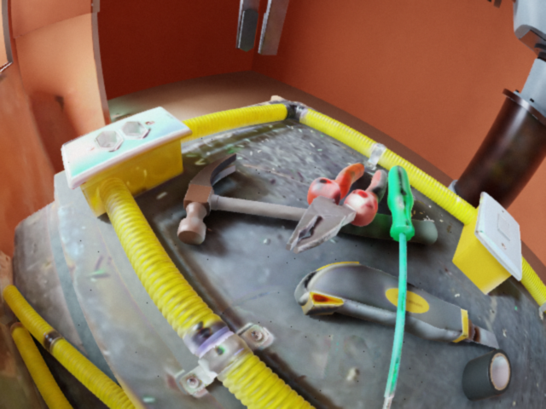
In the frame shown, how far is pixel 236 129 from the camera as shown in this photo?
29.9 centimetres

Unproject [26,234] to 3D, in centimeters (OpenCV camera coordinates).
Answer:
(-35.7, 4.4, 20.9)

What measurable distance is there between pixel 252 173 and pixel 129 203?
0.127 metres

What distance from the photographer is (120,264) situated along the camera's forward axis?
145 mm

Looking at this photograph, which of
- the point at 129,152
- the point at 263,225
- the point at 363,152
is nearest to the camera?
the point at 129,152

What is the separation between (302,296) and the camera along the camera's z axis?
138mm

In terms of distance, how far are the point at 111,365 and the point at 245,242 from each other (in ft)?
0.432

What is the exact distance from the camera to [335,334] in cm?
13.7

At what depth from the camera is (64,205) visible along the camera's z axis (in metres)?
0.166

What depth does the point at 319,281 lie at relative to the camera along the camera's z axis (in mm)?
142

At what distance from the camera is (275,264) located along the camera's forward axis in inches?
6.69

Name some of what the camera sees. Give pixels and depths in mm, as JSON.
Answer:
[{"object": "switch box", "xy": [477, 240], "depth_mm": 168}, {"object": "green screwdriver", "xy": [399, 229], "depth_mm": 170}, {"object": "double socket box", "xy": [115, 153], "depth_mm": 152}, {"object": "yellow conduit", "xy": [182, 303], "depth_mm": 111}, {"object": "red handled pliers", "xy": [356, 205], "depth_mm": 167}]

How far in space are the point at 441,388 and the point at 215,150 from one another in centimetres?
31.4

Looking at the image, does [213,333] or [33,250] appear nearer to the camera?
[213,333]

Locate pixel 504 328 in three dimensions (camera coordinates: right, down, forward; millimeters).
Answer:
(245, 131, 139)

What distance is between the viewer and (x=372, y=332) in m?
0.140

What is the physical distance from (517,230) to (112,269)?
0.411 metres

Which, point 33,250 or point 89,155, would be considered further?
point 33,250
